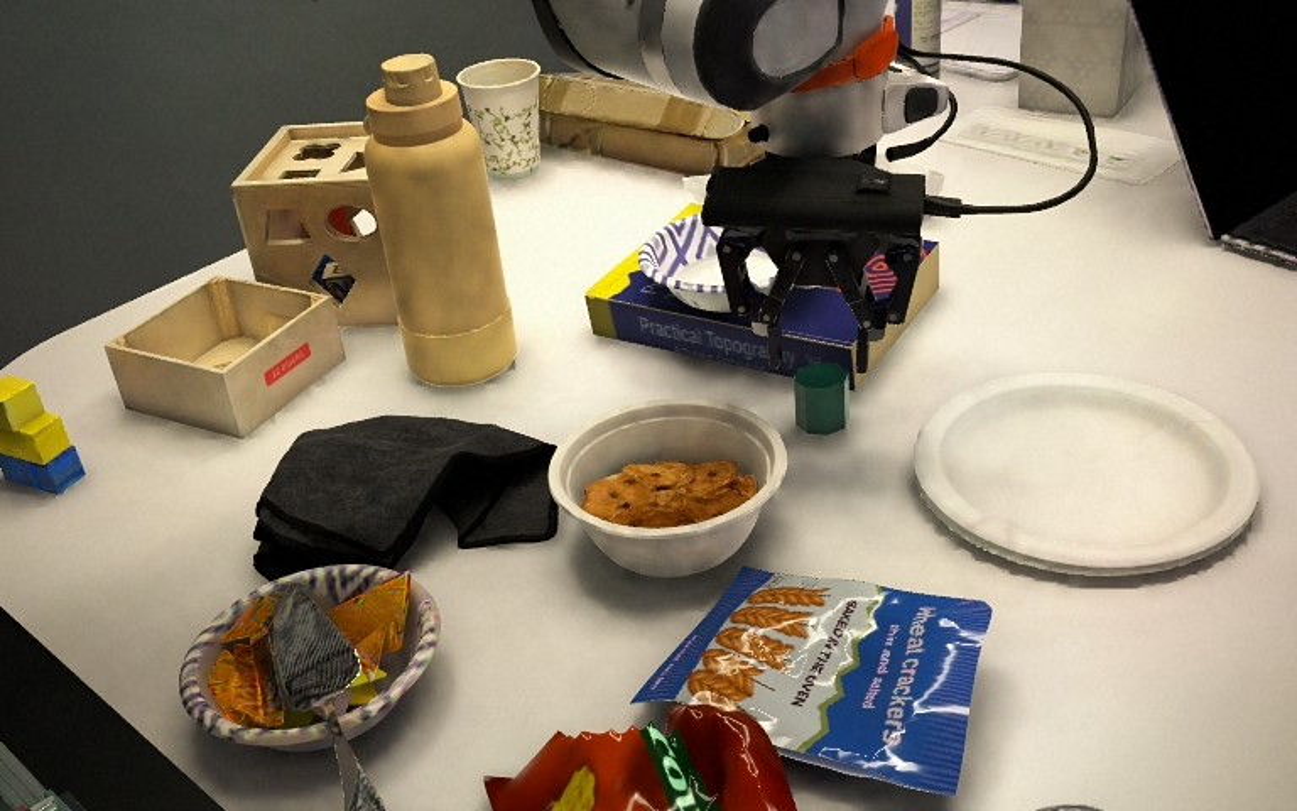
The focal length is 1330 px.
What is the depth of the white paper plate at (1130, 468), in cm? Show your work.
Real size ≈ 22.2 cm
Edges: (914, 474), (1259, 474)
Size in the image = 1259 - 914 = 345 px
Depth = focal length * real size / size in the image = 1330 * 22.2 / 345 = 85.6 cm
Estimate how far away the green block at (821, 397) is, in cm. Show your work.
Real size ≈ 5.2 cm
Edges: (821, 363), (821, 434)
Size in the image = 434 - 363 = 71 px
Depth = focal length * real size / size in the image = 1330 * 5.2 / 71 = 97.4 cm
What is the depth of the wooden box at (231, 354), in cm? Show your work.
Real size ≈ 17.9 cm
Edges: (140, 412), (326, 295)
Size in the image = sqrt((326 - 140)^2 + (412 - 295)^2) = 220 px
Depth = focal length * real size / size in the image = 1330 * 17.9 / 220 = 108.2 cm
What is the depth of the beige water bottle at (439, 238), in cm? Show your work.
Real size ≈ 20.8 cm
Edges: (419, 135), (469, 385)
Size in the image = sqrt((469 - 419)^2 + (385 - 135)^2) = 255 px
Depth = focal length * real size / size in the image = 1330 * 20.8 / 255 = 108.5 cm
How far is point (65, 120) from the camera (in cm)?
225.3
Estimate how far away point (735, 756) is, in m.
0.667
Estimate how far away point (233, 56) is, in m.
2.443
